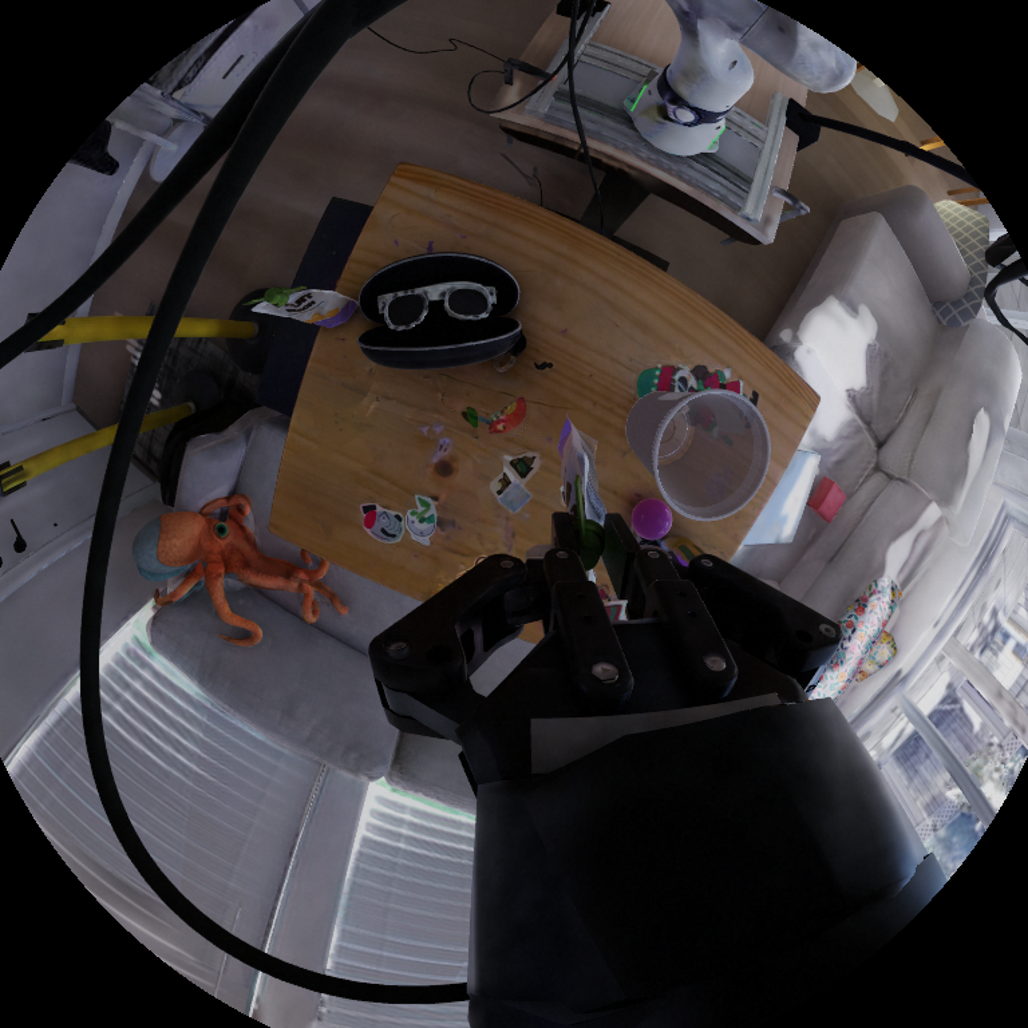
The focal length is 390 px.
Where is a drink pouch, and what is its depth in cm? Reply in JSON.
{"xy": [325, 312], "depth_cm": 33.1}
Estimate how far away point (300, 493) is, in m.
0.452
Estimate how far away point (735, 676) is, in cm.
7.0
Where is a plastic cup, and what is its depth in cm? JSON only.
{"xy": [728, 419], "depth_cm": 33.9}
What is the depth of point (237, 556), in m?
0.891
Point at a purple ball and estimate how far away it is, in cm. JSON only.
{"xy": [652, 522], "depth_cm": 41.9}
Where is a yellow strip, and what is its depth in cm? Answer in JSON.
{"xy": [91, 443], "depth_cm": 72.8}
